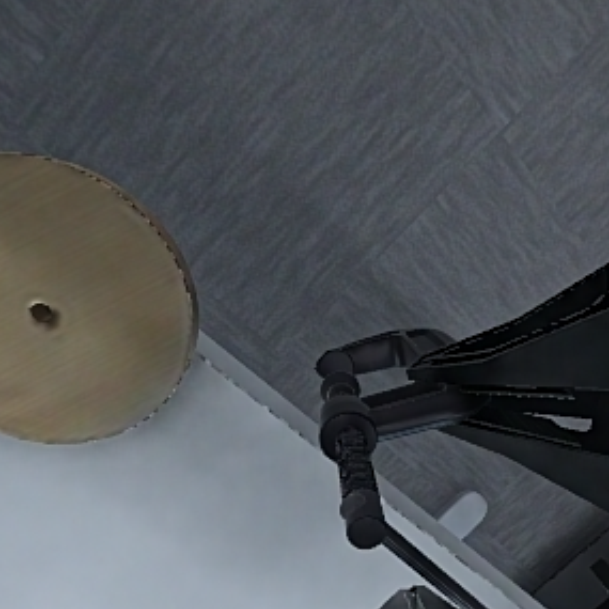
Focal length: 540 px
The camera sees the surface at x=607, y=144 at a depth of 0.877m.
The camera sees the surface at x=105, y=105 at a depth of 0.894m.
The camera sees the surface at x=127, y=84 at a depth of 0.888m.
The camera sees the surface at x=507, y=201 at a depth of 0.896m.
The camera sees the surface at x=541, y=400 at a depth of 0.164m.
The camera sees the surface at x=426, y=184 at a depth of 0.896m.
From where the picture was taken, the surface at x=554, y=116 is about 0.873m away.
